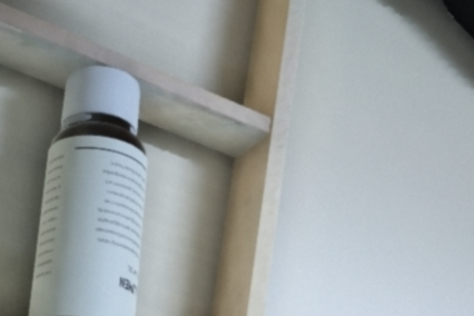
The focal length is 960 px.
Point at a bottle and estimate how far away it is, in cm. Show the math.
Location: (84, 244)
Opposite edges: (40, 224), (141, 236)
Span in pixels = sqrt((141 - 40)^2 + (236 - 224)^2) = 102 px
Real span ≈ 2.7 cm
Distance = focal length * real span / span in pixels = 960 * 2.7 / 102 = 25.4 cm
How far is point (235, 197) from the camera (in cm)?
30.1
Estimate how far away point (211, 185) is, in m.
0.303
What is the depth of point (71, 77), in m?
0.270
